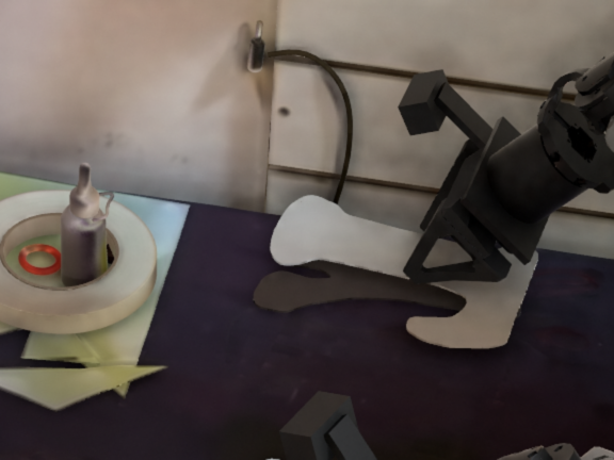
> In this picture, how far from the camera is the point at (437,78)?
2.21 m
> So how far away from us is the glue bottle near (79,244) in this picture?
2.23 m
> Give me the direct distance from the white tape roll near (21,302) to the glue bottle near (79,244).
0.06 m
